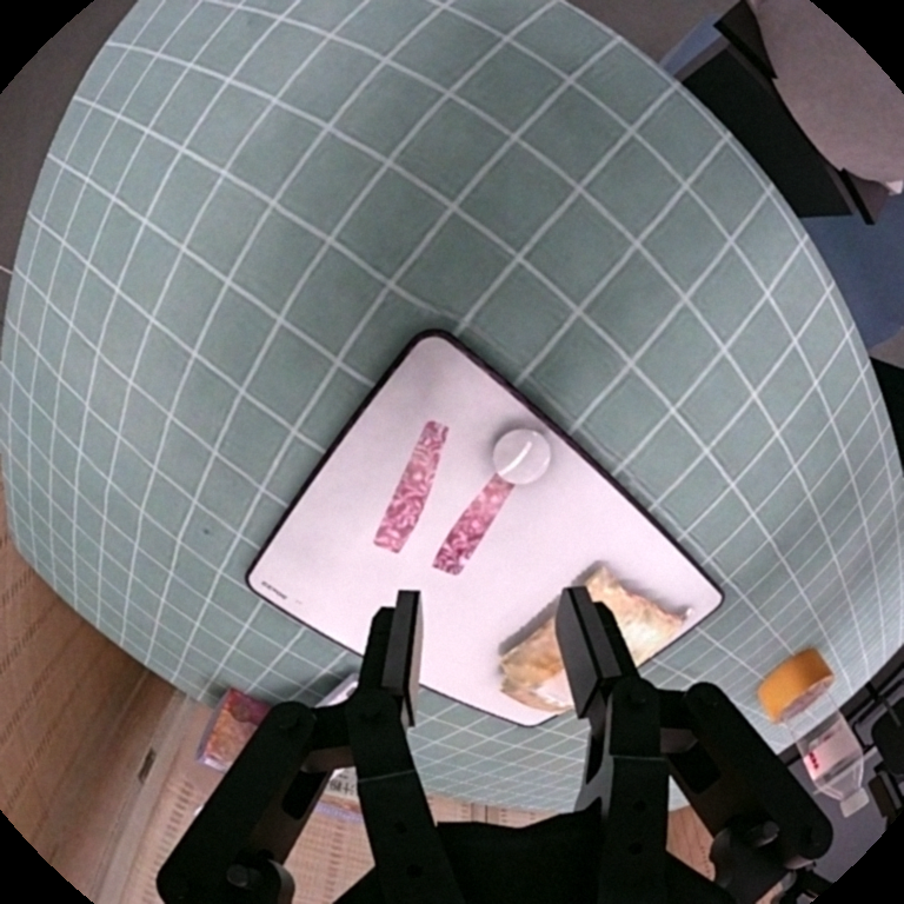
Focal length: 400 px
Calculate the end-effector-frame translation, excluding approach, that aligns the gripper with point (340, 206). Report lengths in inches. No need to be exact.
You'd go 3 inches left and 5 inches up.
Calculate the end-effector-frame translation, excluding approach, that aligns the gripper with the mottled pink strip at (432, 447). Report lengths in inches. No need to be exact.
You'd go 1 inch left and 1 inch up.
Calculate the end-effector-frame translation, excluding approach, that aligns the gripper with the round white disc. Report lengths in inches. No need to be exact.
You'd go 1 inch right and 1 inch up.
